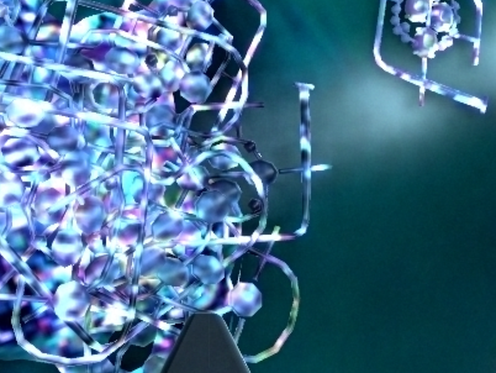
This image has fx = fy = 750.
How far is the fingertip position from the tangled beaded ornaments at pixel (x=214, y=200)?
54mm
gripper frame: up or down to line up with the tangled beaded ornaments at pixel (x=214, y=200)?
down
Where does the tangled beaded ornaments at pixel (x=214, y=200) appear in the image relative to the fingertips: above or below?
above
